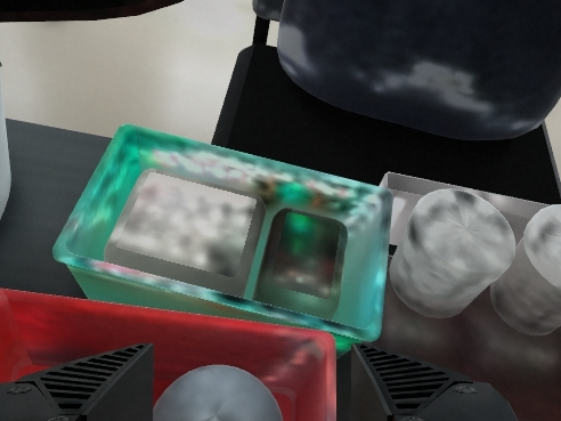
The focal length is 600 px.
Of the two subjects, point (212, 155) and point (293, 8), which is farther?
point (293, 8)

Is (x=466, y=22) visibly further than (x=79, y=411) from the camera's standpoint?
Yes

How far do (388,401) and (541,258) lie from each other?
169 millimetres

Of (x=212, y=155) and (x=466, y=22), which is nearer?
(x=212, y=155)

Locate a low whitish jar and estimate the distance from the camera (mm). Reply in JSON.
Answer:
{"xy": [406, 284], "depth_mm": 301}

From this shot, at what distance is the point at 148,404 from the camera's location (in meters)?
0.187

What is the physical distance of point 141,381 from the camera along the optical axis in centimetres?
17.8

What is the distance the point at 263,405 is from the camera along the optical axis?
24.0cm

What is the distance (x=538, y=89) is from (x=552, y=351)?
0.489 metres

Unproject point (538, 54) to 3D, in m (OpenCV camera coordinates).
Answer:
(0.295, -0.178, 0.670)

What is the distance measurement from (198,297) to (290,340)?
1.73 inches

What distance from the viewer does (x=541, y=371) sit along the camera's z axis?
302mm

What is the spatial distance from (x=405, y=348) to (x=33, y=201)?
22.0 cm

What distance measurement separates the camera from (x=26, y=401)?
0.137m

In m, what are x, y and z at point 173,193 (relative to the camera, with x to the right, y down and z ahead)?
(-0.055, -0.009, 0.307)

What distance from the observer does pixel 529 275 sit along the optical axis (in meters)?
0.287

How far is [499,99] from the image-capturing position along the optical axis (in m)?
0.717

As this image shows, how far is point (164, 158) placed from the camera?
1.060 feet
